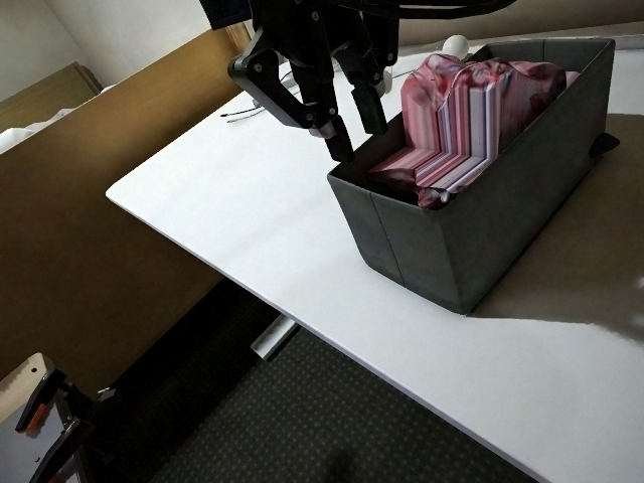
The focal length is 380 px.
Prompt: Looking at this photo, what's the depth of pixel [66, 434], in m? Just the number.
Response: 0.450

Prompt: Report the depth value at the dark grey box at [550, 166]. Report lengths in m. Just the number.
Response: 0.370

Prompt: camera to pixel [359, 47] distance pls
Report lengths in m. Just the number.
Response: 0.253

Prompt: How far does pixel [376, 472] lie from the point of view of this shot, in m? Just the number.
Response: 1.028

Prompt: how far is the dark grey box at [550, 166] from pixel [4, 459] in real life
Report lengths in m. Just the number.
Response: 0.746

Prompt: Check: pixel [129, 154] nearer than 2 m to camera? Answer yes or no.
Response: Yes

